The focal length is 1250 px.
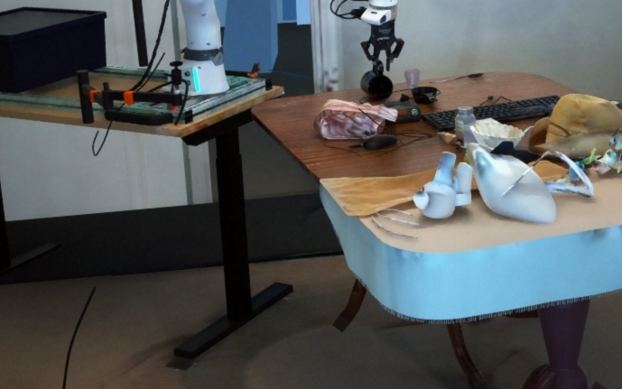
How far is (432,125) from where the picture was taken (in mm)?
3561

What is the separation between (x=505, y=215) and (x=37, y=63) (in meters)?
2.022

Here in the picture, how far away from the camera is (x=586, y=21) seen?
17.904ft

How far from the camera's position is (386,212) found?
289.9 centimetres

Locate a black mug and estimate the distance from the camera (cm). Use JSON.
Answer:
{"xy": [384, 86], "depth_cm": 398.9}

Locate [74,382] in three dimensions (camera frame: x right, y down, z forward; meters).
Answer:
(-0.742, 0.590, 3.956)

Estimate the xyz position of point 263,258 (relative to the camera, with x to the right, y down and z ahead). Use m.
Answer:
(-0.184, 0.247, 4.826)

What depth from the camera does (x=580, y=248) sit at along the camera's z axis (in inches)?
106.44

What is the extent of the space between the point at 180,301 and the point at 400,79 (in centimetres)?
154.8

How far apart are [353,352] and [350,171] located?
3.273ft

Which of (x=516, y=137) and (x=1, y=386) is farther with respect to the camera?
(x=1, y=386)

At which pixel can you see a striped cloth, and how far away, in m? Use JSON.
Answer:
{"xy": [348, 118], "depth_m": 3.511}

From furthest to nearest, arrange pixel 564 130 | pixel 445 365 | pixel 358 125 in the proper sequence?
pixel 445 365 > pixel 358 125 > pixel 564 130

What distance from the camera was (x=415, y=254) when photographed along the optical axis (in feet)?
8.684

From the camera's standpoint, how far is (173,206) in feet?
17.965

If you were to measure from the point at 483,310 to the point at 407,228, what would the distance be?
25.6cm

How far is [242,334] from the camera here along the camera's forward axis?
13.875ft

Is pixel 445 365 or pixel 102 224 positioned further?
pixel 102 224

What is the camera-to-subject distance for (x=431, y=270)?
2.643 metres
